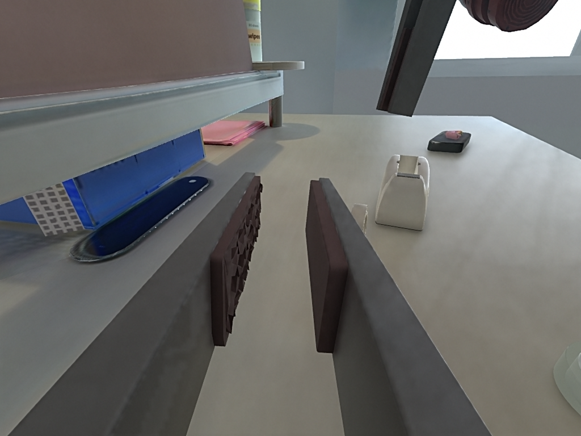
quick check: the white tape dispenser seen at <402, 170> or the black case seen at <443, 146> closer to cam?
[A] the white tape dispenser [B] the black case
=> A
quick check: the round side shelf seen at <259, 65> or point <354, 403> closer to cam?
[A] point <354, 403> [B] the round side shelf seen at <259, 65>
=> A
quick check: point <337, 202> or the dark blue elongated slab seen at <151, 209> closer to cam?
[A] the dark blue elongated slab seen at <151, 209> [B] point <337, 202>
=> B
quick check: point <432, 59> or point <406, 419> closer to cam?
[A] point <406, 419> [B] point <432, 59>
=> A
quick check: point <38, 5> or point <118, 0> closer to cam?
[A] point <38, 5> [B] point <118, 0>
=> A
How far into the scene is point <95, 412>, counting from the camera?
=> 2.1 cm
